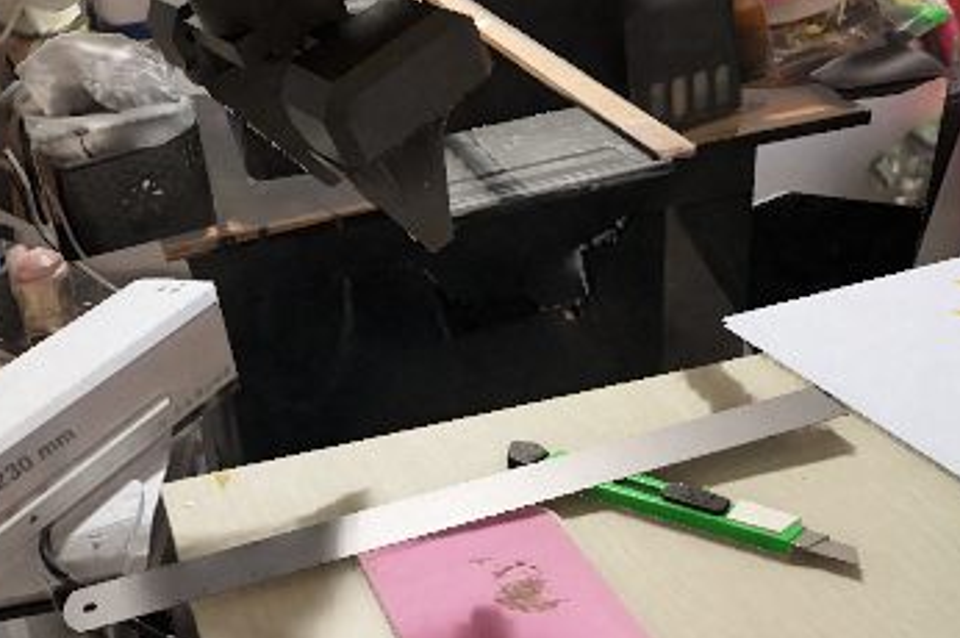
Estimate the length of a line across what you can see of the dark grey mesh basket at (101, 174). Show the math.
Physical size ≈ 12.1 cm
Opposite edges: (41, 190), (203, 149)
Size in pixels = √((203 − 41)² + (190 − 149)²) = 167 px
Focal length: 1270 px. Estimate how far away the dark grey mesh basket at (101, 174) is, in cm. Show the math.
Distance from the camera = focal length × physical size ÷ size in pixels = 1270 × 12.1 ÷ 167 = 92.0 cm
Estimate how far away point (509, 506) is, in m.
0.515
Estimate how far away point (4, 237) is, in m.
0.980
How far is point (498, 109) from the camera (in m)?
1.006
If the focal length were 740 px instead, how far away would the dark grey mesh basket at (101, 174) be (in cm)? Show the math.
Distance from the camera = focal length × physical size ÷ size in pixels = 740 × 12.1 ÷ 167 = 53.6 cm
